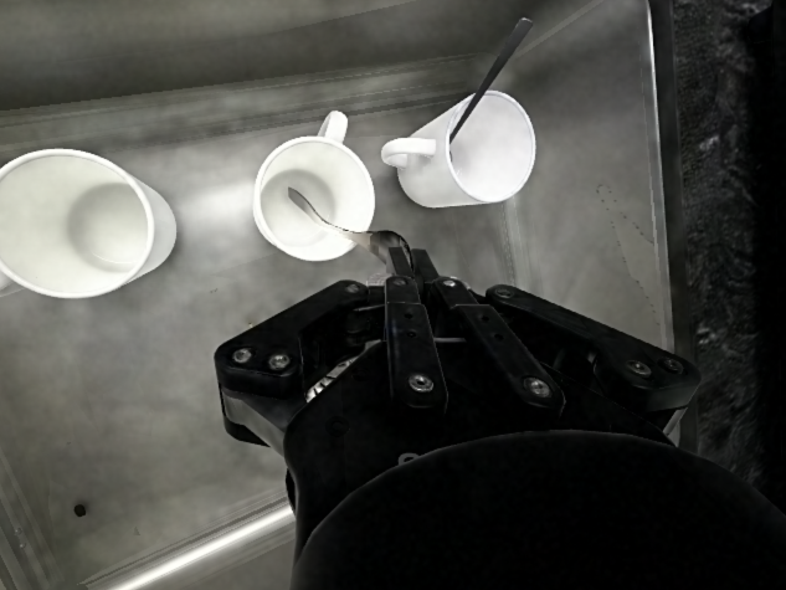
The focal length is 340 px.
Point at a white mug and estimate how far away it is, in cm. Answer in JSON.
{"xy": [27, 206], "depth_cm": 19.6}
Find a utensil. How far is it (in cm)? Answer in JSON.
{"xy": [517, 31], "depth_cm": 18.4}
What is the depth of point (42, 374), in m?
0.256
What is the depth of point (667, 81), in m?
0.225
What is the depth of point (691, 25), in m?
0.220
